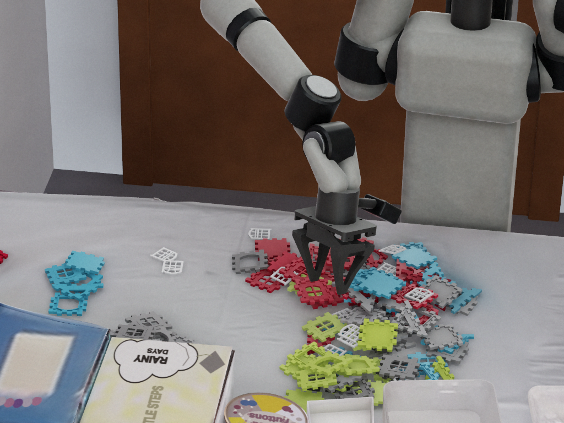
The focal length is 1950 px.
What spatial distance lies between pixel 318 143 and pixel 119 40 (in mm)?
1799

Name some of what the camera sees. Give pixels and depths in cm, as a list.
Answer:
- green gable tile (440, 364): 268.4 cm
- solid green tile (380, 332): 271.1 cm
- grey frame tile (262, 257): 290.1 cm
- green frame tile (313, 368): 263.9 cm

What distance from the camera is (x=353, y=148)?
8.674ft

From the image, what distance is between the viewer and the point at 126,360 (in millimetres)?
2533

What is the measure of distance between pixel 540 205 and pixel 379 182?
1.213 ft

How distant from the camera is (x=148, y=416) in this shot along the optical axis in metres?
2.434

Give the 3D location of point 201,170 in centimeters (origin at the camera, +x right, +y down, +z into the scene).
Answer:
(-18.7, -9.5, 451.6)

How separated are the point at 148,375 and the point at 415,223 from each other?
0.692 m

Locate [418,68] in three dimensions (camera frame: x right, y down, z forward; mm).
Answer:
(201, -211, 2877)

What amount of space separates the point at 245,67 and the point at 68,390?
1978 mm

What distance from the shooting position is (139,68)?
4.382m

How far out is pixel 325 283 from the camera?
283.3 centimetres

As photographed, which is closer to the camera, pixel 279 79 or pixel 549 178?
pixel 279 79

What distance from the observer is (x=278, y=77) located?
267.0cm

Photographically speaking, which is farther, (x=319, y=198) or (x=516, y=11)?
(x=516, y=11)

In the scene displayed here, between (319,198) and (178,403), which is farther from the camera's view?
(319,198)

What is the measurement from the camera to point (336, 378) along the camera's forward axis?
2627 mm

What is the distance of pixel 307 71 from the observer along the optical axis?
2.671m
